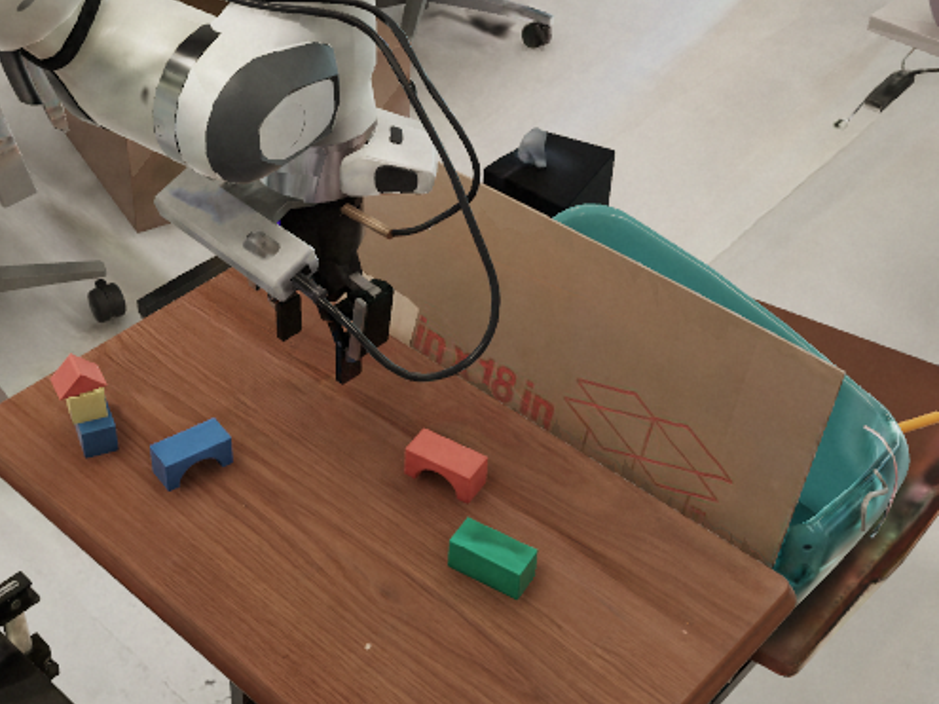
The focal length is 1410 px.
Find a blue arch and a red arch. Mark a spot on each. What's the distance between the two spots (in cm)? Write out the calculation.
Blue arch: at (194, 444), depth ~ 113.4 cm
Red arch: at (461, 477), depth ~ 110.5 cm
Difference in the image plane ~ 21.3 cm
Depth difference = 113.4 - 110.5 = 2.9 cm
Straight-line distance = sqrt(difference in the image plane**2 + depth difference**2) = sqrt(21.3**2 + 2.9**2) = 21.5 cm
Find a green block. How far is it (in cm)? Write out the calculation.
Pixel: (475, 556)
Edges: (451, 539), (532, 577)
Apparent size = sqrt((532 - 451)**2 + (577 - 539)**2) = 89 px
True size ~ 6.6 cm
Distance from the camera = focal length * true size / apparent size = 1410 * 6.6 / 89 = 104.6 cm
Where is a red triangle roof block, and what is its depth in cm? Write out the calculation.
Pixel: (73, 372)
Edges: (51, 382), (98, 366)
Apparent size = sqrt((98 - 51)**2 + (382 - 366)**2) = 50 px
True size ~ 4.0 cm
Distance from the camera = focal length * true size / apparent size = 1410 * 4.0 / 50 = 112.8 cm
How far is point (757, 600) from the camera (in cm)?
103.9
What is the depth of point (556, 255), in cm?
116.0
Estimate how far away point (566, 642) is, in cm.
101.1
